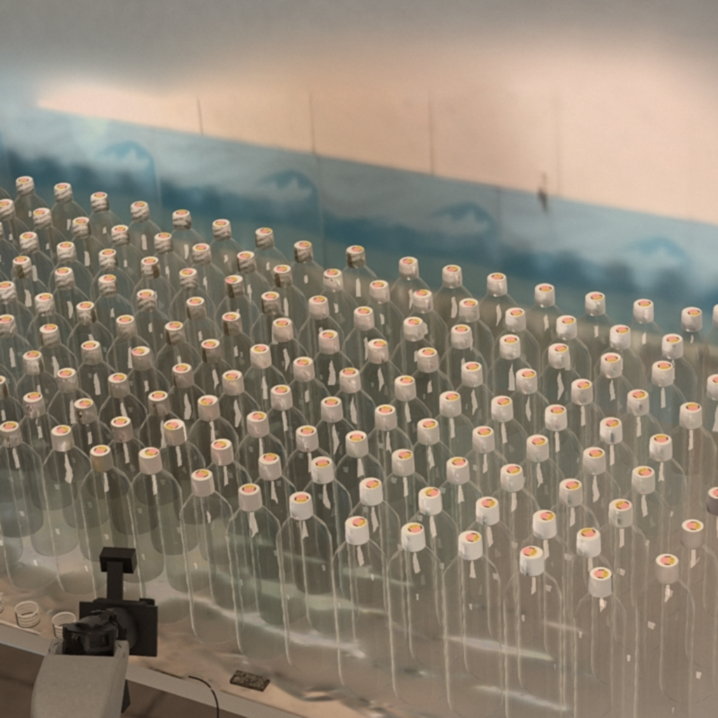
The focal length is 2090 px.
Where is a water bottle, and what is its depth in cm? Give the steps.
Location: (534, 606)
Opposite edges: (504, 632), (561, 632)
Apparent span = 561 − 504 = 57 px
Real span ≈ 6.9 cm
Distance from the camera = focal length × real span / apparent span = 2090 × 6.9 / 57 = 253.0 cm
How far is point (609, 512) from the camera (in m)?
2.56
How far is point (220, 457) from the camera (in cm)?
273.8
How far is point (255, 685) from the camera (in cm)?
270.6
